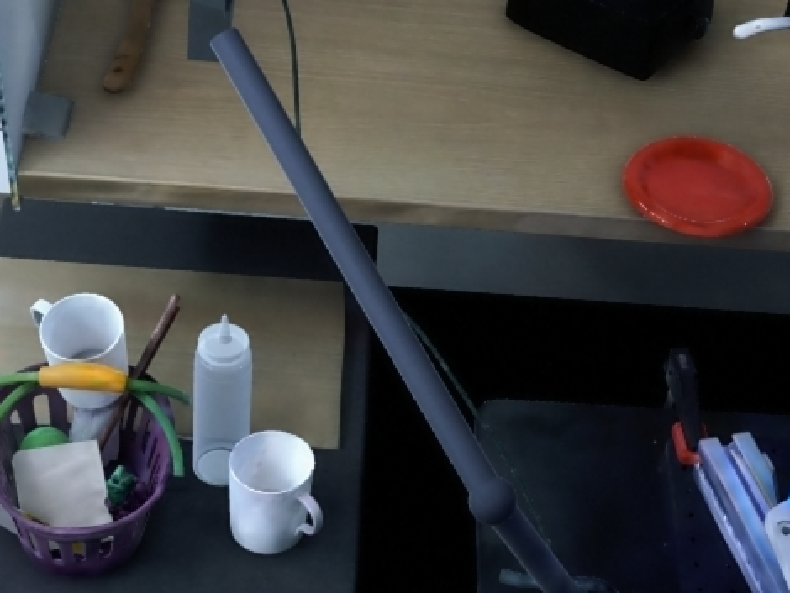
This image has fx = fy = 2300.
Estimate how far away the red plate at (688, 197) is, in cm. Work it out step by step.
Actual size: about 13.5 cm
Edges: (623, 177), (772, 195)
Apparent size = sqrt((772 - 623)^2 + (195 - 177)^2) = 150 px
Depth = focal length * actual size / apparent size = 2300 * 13.5 / 150 = 207.0 cm
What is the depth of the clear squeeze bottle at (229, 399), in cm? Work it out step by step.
Actual size: about 5.0 cm
Edges: (193, 399), (250, 399)
Apparent size = 250 - 193 = 57 px
Depth = focal length * actual size / apparent size = 2300 * 5.0 / 57 = 201.8 cm
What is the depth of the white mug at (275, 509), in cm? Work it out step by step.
Actual size: about 10.5 cm
Edges: (272, 432), (277, 552)
Apparent size = sqrt((277 - 272)^2 + (552 - 432)^2) = 120 px
Depth = focal length * actual size / apparent size = 2300 * 10.5 / 120 = 201.2 cm
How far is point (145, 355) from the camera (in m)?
2.052
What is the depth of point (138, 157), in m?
2.087
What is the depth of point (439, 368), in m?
3.031
